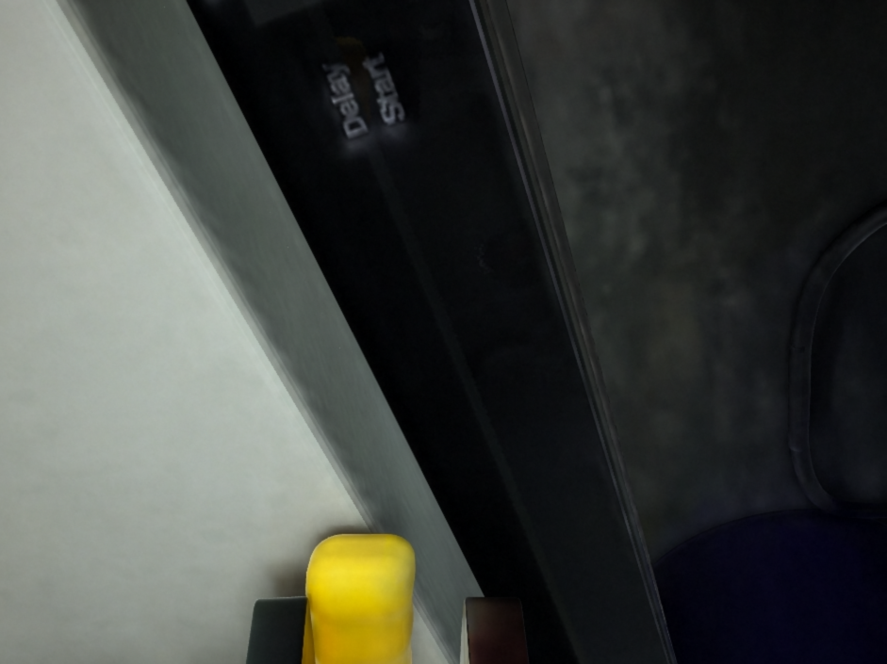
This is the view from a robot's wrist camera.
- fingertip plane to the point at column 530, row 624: 9 cm.
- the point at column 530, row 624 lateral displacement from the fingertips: 3 cm right.
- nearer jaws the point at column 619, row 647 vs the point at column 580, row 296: The point at column 619, row 647.
